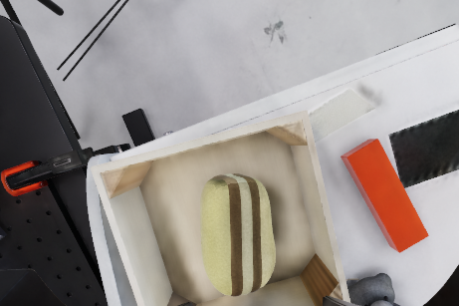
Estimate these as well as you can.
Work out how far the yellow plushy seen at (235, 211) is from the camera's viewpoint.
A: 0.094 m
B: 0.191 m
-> B
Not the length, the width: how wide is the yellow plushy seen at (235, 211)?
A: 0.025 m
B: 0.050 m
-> B
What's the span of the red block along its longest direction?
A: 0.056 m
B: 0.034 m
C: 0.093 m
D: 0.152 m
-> C
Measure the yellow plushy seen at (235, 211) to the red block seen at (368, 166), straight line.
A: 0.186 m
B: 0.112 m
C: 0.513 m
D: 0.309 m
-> B
